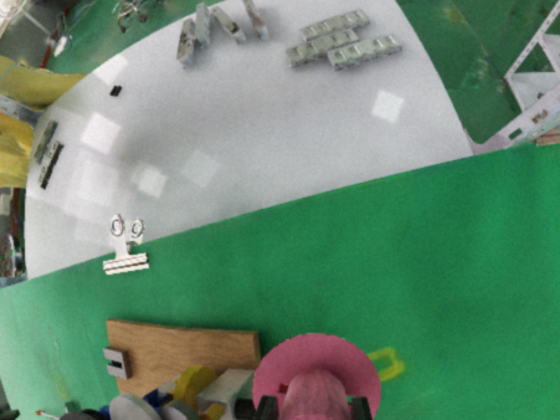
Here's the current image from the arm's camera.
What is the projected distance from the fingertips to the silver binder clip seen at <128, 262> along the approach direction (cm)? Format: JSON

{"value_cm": 16.3}

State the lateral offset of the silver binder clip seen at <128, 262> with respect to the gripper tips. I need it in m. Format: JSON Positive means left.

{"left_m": 0.210}

